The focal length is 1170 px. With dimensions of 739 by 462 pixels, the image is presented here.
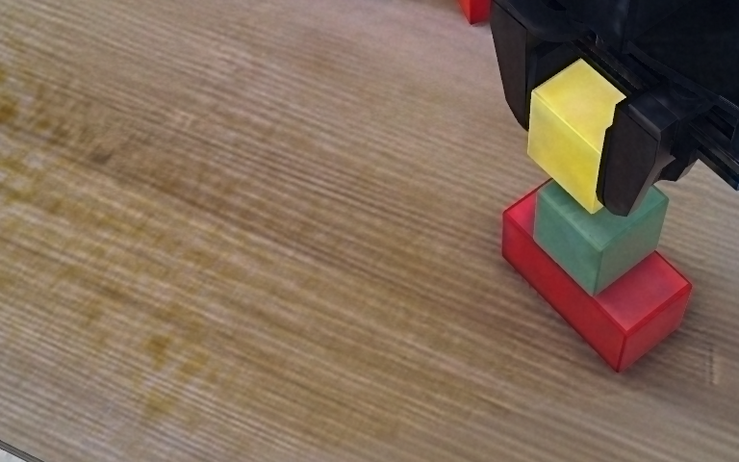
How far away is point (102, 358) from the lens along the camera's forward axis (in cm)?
41.0

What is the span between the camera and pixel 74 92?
0.474 meters

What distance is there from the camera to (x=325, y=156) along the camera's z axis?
17.60 inches

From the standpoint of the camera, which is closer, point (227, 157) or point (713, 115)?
point (713, 115)

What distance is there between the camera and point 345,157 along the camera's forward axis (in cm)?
44.6

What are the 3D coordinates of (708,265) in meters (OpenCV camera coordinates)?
(0.119, 0.012, 0.410)

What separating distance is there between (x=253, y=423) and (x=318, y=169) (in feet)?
0.341

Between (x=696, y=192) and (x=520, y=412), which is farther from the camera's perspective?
(x=696, y=192)

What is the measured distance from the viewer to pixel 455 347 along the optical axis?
0.401 metres

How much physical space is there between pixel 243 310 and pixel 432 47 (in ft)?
0.446

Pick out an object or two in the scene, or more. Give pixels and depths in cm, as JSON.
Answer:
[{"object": "red rectangular block", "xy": [628, 299], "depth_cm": 37.2}]

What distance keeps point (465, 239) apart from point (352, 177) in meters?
0.051

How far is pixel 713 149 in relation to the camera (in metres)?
0.282

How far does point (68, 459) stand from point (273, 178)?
128 mm

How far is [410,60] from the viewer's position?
1.536 ft

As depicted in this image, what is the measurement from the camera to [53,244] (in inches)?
17.17

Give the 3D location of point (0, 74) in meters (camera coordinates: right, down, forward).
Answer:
(-0.153, -0.065, 0.482)

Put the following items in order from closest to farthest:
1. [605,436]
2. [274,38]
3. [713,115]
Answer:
[713,115], [605,436], [274,38]
